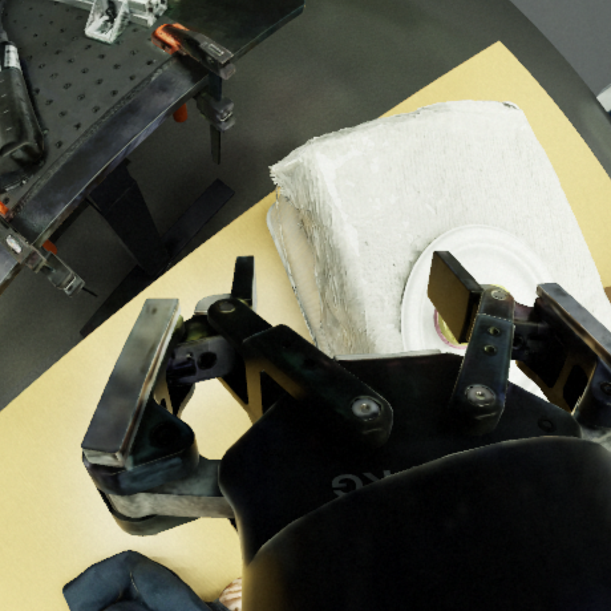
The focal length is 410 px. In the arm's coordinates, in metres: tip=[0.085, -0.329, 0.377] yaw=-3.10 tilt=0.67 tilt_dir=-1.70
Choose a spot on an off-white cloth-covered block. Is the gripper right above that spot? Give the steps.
Off-white cloth-covered block: pixel (464, 150)
Going straight down, the gripper lands at: (265, 322)
Offset right in the image ≈ 0.175 m
Offset up in the image ≈ 0.143 m
Image right, in the arm's axes = (cos(yaw), sin(yaw)) = (cos(-3.10), sin(-3.10)) = (-0.999, -0.042)
Image up, in the arm's axes = (-sin(yaw), cos(yaw)) = (0.042, -0.999)
Move = offset right × image right + offset up × image up = 0.175 × (-0.999, -0.042) + 0.143 × (0.042, -0.999) = (-0.169, -0.150) m
Goal = tip + move = (0.085, -0.329) + (-0.169, -0.150) = (-0.084, -0.479) m
Length of the move = √((-0.169)² + (-0.150)²) = 0.226 m
Lined up (within 0.02 m)? 0.226 ≥ 0.02, so no
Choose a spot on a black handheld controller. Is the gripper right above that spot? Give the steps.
Black handheld controller: pixel (9, 116)
Going straight down, the gripper lands at: (265, 322)
Offset right in the image ≈ -0.253 m
Offset up in the image ≈ 0.177 m
Image right, in the arm's axes = (cos(yaw), sin(yaw)) = (cos(-3.10), sin(-3.10)) = (-0.999, -0.042)
Image up, in the arm's axes = (-sin(yaw), cos(yaw)) = (0.042, -0.999)
Move = offset right × image right + offset up × image up = -0.253 × (-0.999, -0.042) + 0.177 × (0.042, -0.999) = (0.260, -0.166) m
Goal = tip + move = (0.085, -0.329) + (0.260, -0.166) = (0.345, -0.495) m
Length of the move = √(0.260² + (-0.166)²) = 0.308 m
Lined up (within 0.02 m)? 0.308 ≥ 0.02, so no
